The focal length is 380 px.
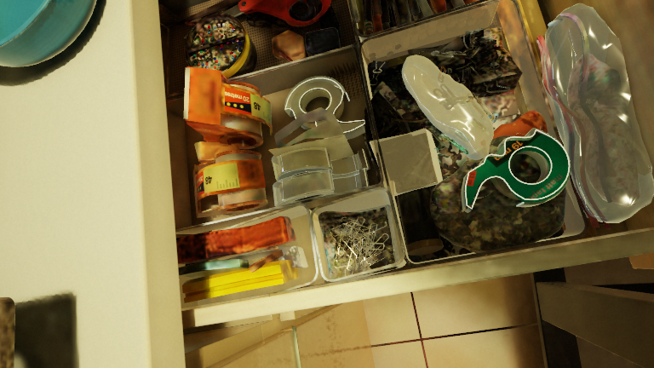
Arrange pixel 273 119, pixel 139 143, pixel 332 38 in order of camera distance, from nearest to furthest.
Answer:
pixel 139 143 < pixel 332 38 < pixel 273 119

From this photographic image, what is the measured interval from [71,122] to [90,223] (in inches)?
2.82

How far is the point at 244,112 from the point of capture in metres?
0.38

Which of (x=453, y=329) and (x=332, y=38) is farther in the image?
(x=453, y=329)

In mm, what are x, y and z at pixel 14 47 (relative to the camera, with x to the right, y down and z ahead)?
(-185, -81, 225)

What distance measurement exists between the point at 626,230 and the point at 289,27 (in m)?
0.41

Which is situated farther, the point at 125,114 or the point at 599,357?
the point at 599,357

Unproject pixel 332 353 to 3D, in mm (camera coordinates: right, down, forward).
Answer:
(8, 257, 578)

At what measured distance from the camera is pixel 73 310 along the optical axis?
0.22m

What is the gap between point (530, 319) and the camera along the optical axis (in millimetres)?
979

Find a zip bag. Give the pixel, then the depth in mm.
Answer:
(583, 83), 312 mm

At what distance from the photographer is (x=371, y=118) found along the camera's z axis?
0.37 meters

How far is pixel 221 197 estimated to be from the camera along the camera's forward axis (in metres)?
0.37

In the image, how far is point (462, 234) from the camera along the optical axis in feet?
1.09

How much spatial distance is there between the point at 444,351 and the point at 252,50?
2.999 feet

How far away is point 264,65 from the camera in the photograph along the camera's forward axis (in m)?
0.46

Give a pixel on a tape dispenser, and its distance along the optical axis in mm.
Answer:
(500, 173), 310 mm

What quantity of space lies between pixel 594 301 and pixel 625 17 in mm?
469

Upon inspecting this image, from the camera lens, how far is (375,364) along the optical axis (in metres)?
1.04
